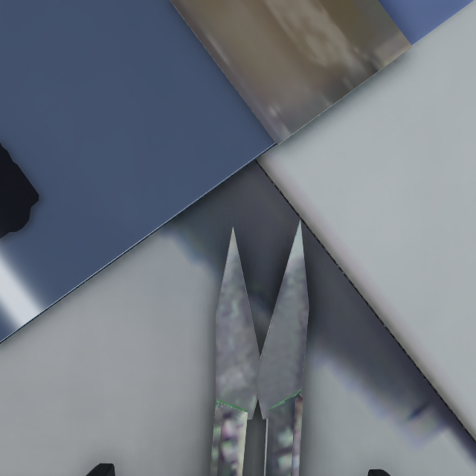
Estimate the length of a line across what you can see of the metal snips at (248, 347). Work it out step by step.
Real size ≈ 1.9 cm
Edges: (215, 346), (304, 349)
Size in the image = √((304 − 215)² + (349 − 346)²) = 89 px
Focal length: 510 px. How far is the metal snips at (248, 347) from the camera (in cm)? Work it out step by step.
Depth = focal length × real size / size in the image = 510 × 1.9 / 89 = 10.9 cm
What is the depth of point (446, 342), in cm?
11.7
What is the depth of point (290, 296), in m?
0.111
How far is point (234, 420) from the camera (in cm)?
10.8
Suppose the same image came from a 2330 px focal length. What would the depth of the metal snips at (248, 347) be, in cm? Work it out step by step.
Depth = focal length × real size / size in the image = 2330 × 1.9 / 89 = 49.7 cm
